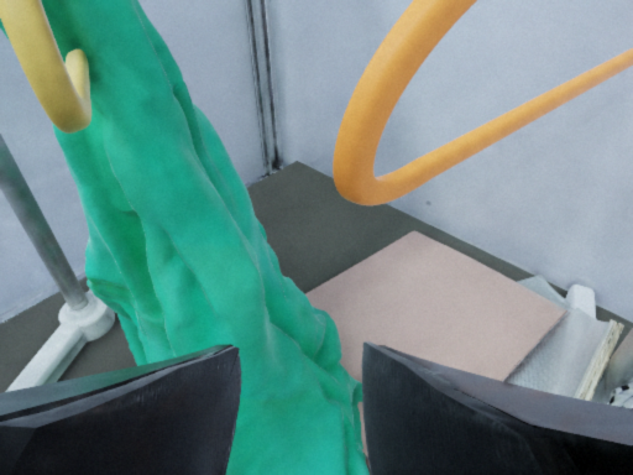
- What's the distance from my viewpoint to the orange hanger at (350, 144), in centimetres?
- Close to 9.5 centimetres.
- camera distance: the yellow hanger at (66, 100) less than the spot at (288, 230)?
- yes
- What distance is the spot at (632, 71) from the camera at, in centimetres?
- Looks like 41.1 centimetres.
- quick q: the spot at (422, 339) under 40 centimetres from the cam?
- no
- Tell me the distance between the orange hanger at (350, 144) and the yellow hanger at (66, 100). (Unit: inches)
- Roughly 2.6 inches in a straight line.
